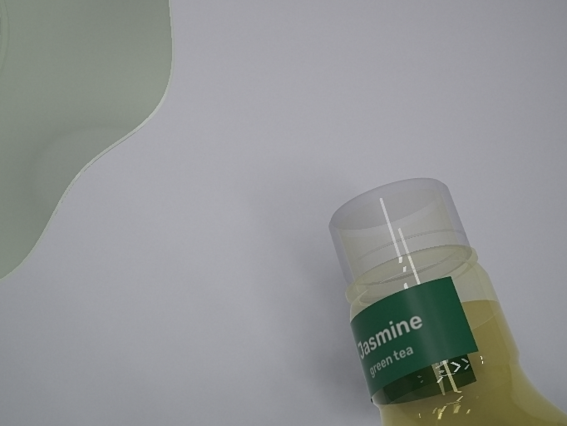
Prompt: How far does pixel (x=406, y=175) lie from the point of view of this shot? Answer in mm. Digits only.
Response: 426

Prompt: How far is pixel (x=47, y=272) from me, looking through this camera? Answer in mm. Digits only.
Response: 428

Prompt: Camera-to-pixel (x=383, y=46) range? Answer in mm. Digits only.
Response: 443

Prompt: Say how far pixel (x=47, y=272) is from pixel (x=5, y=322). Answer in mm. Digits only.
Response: 20

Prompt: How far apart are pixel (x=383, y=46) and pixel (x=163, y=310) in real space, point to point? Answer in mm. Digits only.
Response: 113

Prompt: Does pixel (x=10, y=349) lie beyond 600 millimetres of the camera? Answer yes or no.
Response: No.

